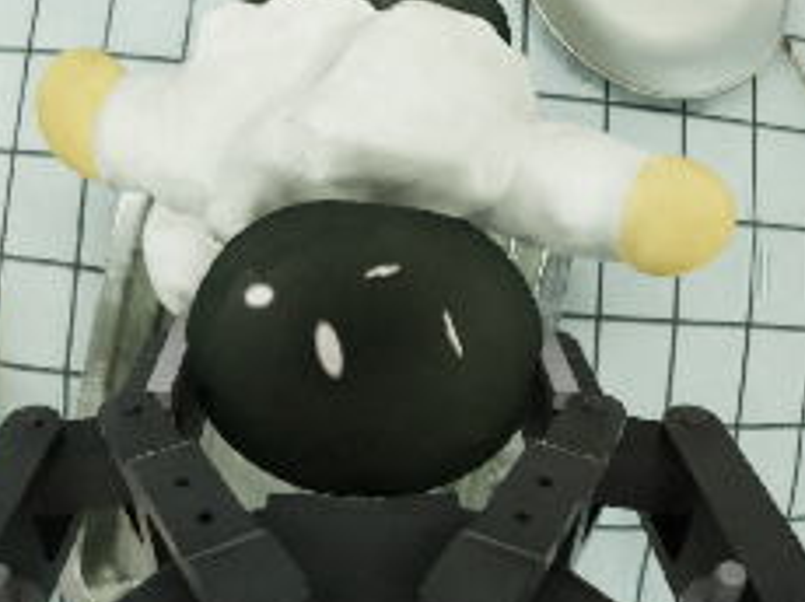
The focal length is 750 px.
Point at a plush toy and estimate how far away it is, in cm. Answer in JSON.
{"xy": [295, 232], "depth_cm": 14.8}
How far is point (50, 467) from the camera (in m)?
0.122
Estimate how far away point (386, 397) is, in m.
0.134
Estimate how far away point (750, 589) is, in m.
0.089
